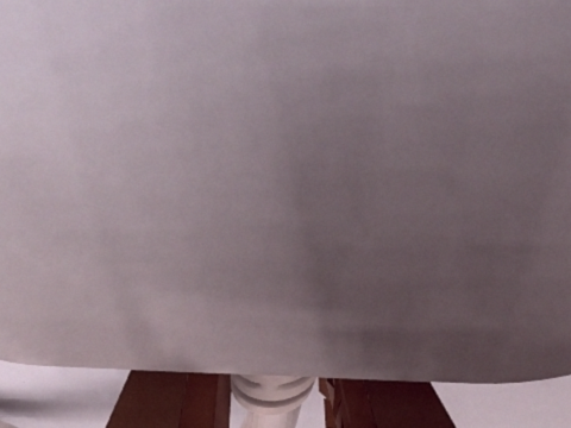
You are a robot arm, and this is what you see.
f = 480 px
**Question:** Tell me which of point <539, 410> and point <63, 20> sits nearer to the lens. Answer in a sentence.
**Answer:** Measured from the camera, the closer of point <539, 410> and point <63, 20> is point <63, 20>.

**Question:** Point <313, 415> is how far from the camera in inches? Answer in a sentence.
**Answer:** Looking through the camera, point <313, 415> is about 4.0 inches away.

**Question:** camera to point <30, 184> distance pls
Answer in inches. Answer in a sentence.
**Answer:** From where the picture was taken, point <30, 184> is about 1.2 inches away.

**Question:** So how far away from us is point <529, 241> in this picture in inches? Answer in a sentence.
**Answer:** From the look of it, point <529, 241> is 1.2 inches from the camera.

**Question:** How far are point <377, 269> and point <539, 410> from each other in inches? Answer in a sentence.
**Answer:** The estimated distance from point <539, 410> to point <377, 269> is 3.3 inches.

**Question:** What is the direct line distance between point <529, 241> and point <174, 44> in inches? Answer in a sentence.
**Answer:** Point <529, 241> and point <174, 44> are 0.9 inches apart.

